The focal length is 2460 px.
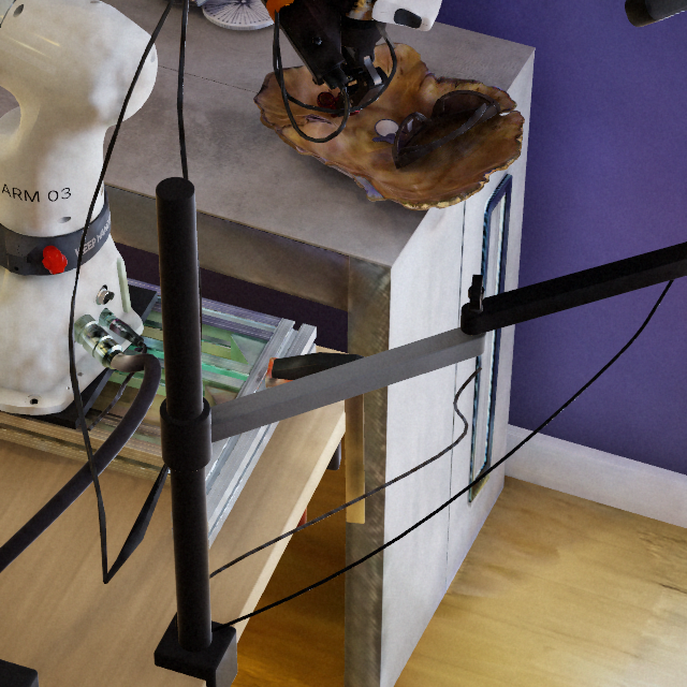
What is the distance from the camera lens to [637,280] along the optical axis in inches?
84.38

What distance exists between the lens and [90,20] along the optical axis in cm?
219.8

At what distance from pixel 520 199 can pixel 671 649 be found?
0.641m

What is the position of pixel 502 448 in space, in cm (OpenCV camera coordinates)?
(22.0, 14.4, 339.1)

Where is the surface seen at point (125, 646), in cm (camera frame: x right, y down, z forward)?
(-19.8, 27.4, 222.3)

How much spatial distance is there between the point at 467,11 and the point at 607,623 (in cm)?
85.0

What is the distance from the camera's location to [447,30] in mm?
2978

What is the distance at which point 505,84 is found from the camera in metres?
2.898

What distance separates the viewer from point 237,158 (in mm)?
2789

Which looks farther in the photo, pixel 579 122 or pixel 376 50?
pixel 579 122

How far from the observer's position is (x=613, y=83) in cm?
299.0

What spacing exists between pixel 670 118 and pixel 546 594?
703 mm

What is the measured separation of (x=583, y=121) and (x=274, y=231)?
53.5 cm

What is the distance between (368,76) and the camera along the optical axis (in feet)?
8.834

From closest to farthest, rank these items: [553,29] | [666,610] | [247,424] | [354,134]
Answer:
[247,424]
[354,134]
[553,29]
[666,610]

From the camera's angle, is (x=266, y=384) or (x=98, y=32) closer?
(x=98, y=32)

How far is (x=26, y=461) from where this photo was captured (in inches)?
94.27
